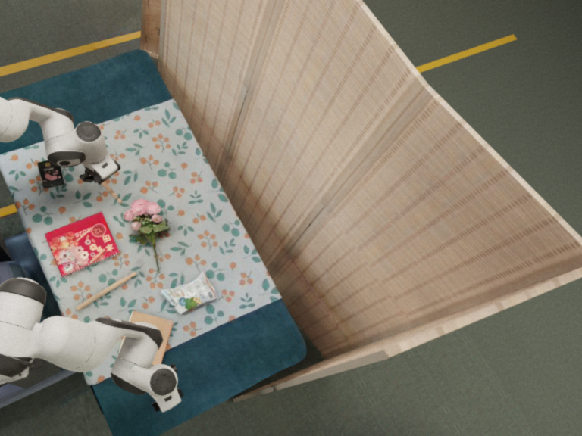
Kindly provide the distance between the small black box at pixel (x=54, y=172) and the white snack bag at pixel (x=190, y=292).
about 0.66 m
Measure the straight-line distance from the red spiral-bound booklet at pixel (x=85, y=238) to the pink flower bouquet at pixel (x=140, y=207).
about 0.23 m
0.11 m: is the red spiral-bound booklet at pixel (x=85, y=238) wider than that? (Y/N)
Y
